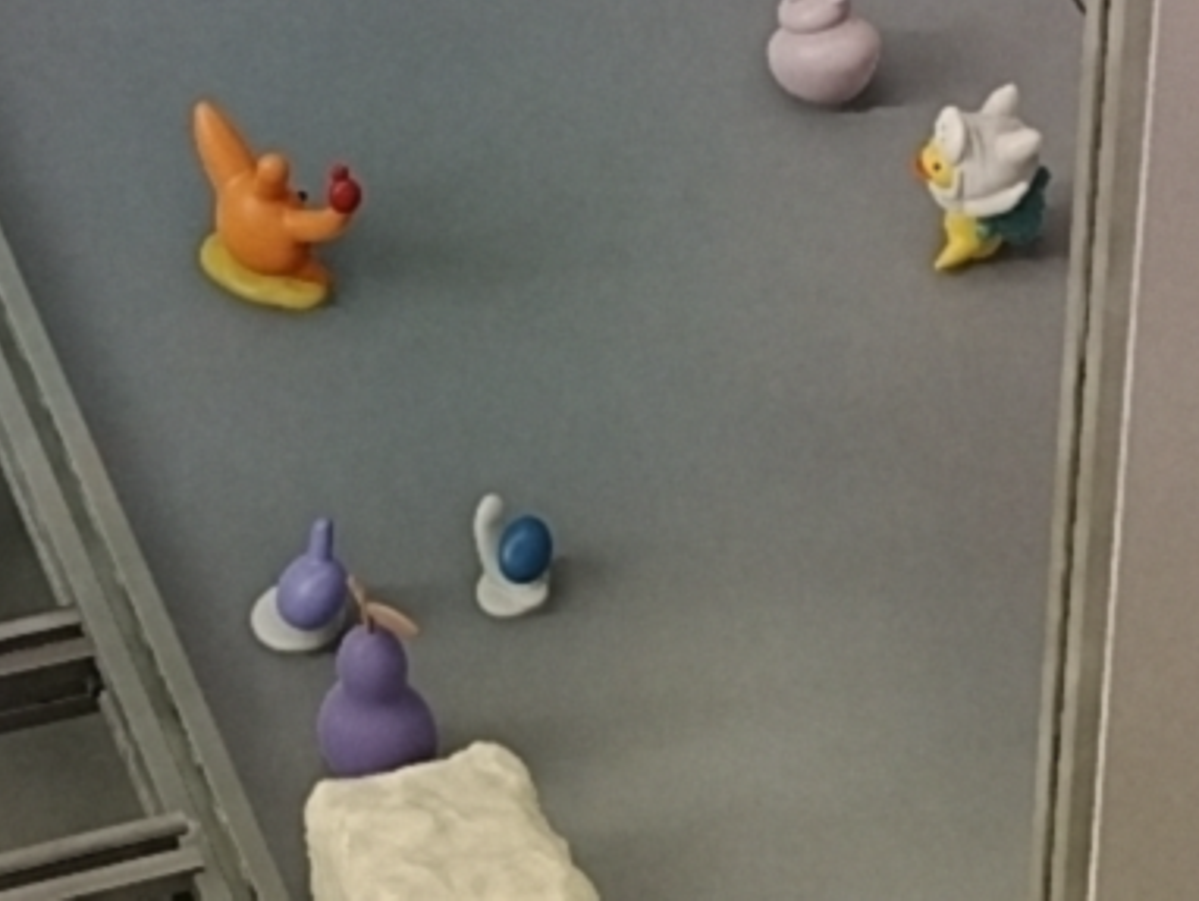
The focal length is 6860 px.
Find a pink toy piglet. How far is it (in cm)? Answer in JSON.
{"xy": [842, 45], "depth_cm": 274.2}
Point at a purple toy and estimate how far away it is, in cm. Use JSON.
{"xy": [309, 616], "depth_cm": 250.8}
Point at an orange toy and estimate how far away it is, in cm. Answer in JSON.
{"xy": [243, 252], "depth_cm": 266.9}
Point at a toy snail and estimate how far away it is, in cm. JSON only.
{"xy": [500, 591], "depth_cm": 253.6}
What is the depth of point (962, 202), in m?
2.668
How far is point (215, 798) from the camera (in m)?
2.448
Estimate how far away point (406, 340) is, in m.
2.657
